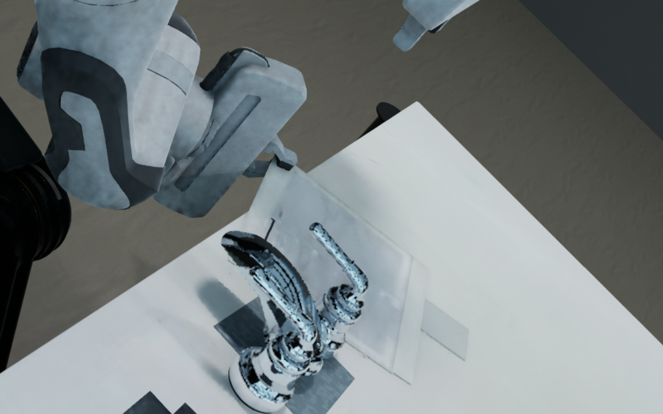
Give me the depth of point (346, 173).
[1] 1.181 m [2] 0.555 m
1

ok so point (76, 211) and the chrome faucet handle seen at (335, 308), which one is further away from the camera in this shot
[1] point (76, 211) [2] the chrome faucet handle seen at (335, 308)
1

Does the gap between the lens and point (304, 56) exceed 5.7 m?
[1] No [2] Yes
1

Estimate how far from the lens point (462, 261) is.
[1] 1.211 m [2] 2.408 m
1

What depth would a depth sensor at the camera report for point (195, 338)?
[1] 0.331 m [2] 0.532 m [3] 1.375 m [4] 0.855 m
4

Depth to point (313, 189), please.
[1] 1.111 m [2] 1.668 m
1

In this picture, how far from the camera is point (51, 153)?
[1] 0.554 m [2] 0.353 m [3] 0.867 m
3

